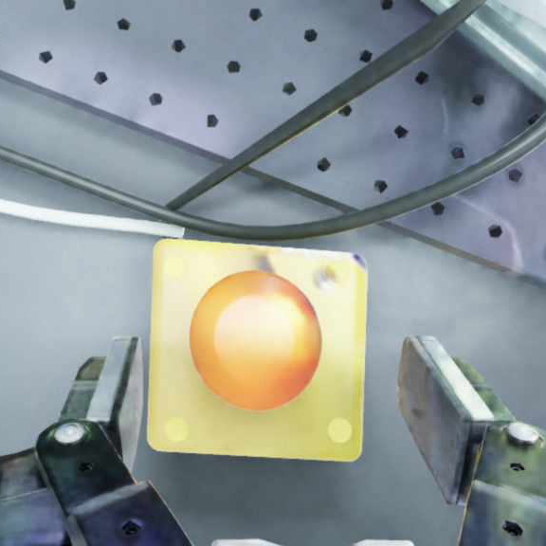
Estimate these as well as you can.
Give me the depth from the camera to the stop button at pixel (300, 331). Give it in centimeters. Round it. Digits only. 16
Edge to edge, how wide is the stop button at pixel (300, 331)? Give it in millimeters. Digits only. 73
